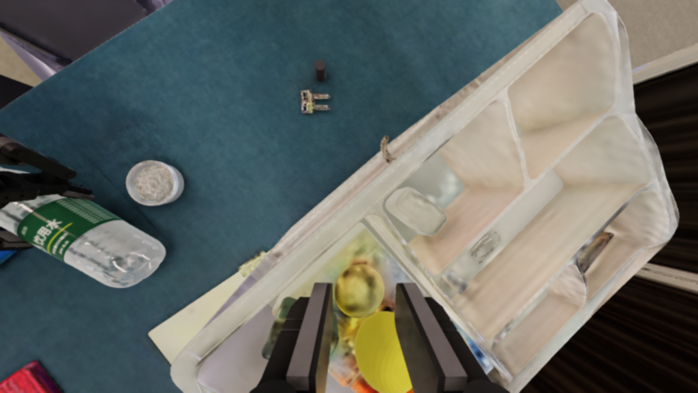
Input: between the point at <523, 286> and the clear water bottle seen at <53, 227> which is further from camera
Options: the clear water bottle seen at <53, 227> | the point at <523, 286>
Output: the clear water bottle seen at <53, 227>
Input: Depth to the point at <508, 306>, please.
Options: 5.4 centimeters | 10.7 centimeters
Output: 10.7 centimeters
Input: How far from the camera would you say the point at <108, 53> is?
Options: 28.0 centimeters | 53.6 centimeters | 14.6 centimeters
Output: 28.0 centimeters
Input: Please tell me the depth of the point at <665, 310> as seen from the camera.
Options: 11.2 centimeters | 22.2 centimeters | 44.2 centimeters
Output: 44.2 centimeters
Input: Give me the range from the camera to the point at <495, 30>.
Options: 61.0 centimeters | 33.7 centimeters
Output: 33.7 centimeters
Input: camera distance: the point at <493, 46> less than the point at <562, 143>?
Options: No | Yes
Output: No
